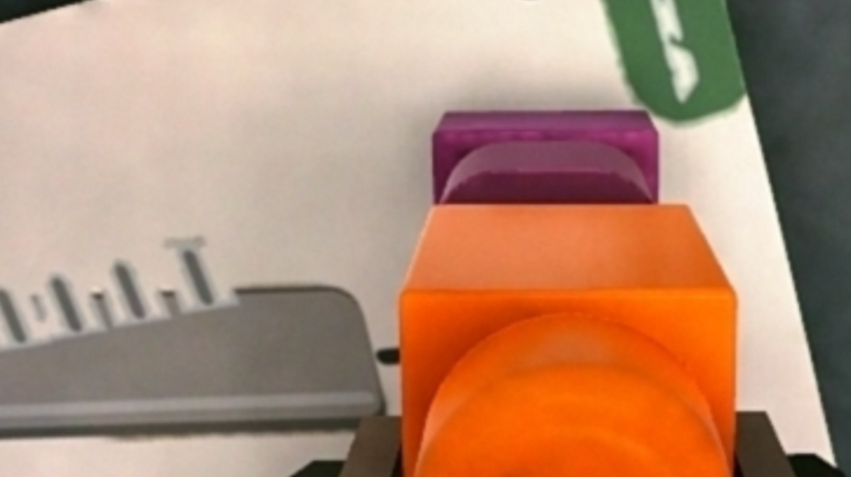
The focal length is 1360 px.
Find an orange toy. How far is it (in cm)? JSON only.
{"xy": [570, 381], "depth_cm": 10.8}
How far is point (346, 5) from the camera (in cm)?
20.1
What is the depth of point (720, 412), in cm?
12.7
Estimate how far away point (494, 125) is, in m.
0.190
